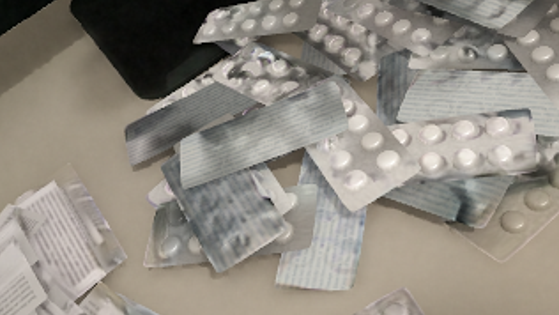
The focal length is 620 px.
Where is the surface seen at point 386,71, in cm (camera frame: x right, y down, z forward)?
(5.4, -4.3, 30.8)

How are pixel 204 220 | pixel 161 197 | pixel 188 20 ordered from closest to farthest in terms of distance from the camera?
pixel 204 220, pixel 161 197, pixel 188 20

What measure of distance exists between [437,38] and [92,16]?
0.269m

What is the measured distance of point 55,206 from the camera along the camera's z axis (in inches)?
12.92

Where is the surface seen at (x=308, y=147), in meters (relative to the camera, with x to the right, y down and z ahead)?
(0.013, -0.004, 0.276)

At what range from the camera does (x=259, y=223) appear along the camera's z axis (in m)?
0.257

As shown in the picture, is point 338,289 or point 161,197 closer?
point 338,289

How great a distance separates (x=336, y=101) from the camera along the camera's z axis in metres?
0.279

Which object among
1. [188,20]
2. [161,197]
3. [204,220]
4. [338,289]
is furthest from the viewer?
[188,20]

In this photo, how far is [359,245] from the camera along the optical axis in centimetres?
24.7

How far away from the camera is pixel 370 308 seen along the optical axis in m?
0.230

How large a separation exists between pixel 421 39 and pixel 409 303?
13.5 centimetres

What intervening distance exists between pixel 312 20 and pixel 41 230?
181 millimetres

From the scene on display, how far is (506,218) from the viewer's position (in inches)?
9.04

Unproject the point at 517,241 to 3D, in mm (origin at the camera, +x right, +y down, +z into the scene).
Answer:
(88, 31, 225)

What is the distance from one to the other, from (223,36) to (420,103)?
0.463ft

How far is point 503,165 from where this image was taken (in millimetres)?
238

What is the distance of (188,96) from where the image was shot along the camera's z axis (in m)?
0.346

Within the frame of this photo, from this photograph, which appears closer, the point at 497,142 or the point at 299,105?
the point at 497,142

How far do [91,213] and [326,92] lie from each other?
0.446 ft

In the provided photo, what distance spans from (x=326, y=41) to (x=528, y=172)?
142mm

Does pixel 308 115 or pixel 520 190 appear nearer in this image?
pixel 520 190

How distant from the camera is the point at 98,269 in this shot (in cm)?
28.7
